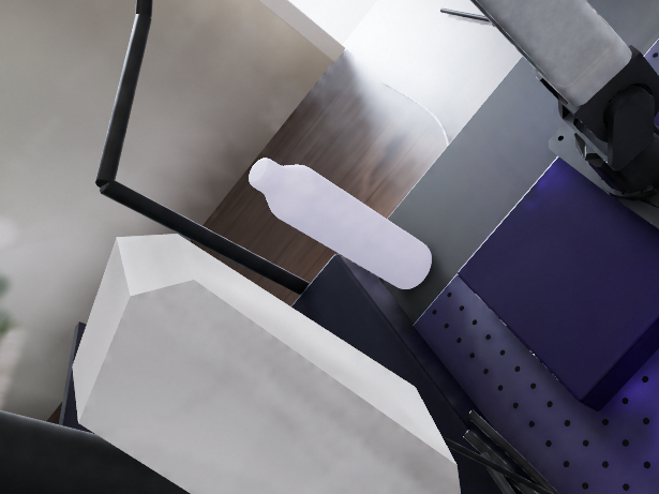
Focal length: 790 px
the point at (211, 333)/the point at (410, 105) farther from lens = point at (410, 105)
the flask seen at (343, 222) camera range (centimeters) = 80.7
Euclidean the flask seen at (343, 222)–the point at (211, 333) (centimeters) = 65.3
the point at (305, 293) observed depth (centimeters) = 91.5
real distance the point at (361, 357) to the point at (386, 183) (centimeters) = 196.7
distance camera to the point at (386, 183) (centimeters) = 213.9
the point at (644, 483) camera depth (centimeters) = 63.6
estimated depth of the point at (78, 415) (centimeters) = 16.3
